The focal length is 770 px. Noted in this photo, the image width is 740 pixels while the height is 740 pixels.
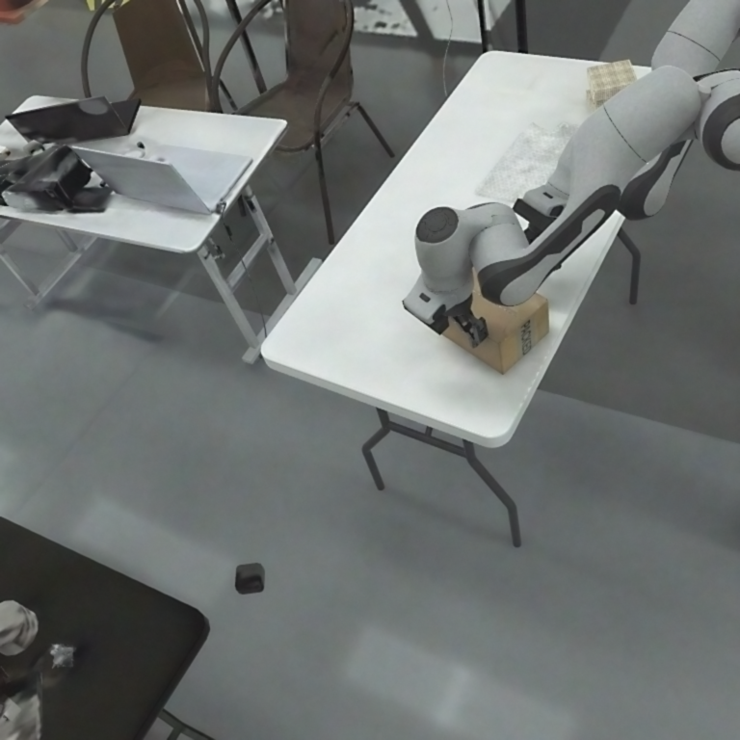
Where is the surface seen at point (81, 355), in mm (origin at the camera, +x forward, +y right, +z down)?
(2954, -1103, -57)

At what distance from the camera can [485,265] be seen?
1.230 meters

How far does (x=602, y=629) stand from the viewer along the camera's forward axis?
194.1 cm

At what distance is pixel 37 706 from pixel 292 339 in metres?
0.854

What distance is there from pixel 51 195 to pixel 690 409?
1.987m

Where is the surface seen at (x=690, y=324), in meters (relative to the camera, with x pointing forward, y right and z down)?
(2.447, 1.014, -0.145)

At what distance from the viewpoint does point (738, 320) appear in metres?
2.417

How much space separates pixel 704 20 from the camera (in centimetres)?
135.5

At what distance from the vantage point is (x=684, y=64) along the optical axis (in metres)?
1.377

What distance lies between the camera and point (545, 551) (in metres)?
2.095

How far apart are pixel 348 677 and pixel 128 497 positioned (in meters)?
0.959

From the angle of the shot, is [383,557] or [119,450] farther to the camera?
[119,450]

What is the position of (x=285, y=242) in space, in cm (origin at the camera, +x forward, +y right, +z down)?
(310.2, -33.8, -51.2)

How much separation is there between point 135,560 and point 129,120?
1442 millimetres

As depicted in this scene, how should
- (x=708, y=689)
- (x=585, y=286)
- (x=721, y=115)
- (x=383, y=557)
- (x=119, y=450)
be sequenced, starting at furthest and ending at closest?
(x=119, y=450) → (x=383, y=557) → (x=708, y=689) → (x=585, y=286) → (x=721, y=115)

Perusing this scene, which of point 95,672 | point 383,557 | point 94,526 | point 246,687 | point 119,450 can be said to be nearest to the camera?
point 95,672

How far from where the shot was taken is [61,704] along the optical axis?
54.17 inches

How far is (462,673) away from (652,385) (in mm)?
1027

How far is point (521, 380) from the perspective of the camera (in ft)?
4.967

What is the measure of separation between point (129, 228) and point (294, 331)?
2.703ft

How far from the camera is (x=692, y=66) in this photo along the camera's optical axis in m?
1.375

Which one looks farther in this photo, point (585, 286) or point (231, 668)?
point (231, 668)

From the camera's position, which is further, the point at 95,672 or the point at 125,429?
the point at 125,429
